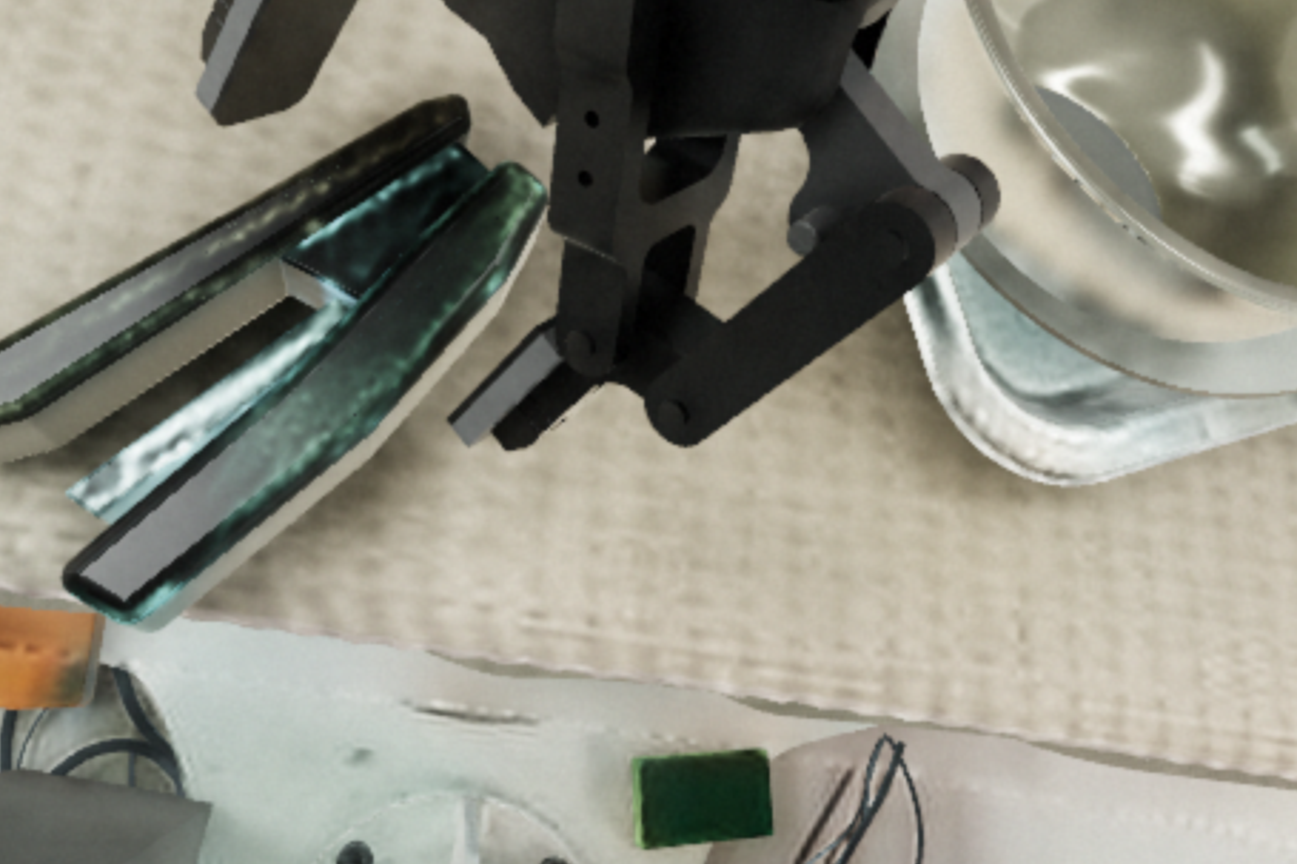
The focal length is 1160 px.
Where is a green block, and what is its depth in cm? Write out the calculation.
Pixel: (705, 814)
Endpoints: (632, 803), (772, 792)
Size in the image = √((772 − 632)² + (803 − 792)²) = 140 px
Real size ≈ 11.4 cm
Depth = focal length × real size ÷ size in the image = 1160 × 11.4 ÷ 140 = 94.5 cm
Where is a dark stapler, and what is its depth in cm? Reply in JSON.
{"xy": [255, 460], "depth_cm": 21.4}
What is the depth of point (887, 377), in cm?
28.7
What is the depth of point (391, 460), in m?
0.251
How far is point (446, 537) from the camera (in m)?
0.249
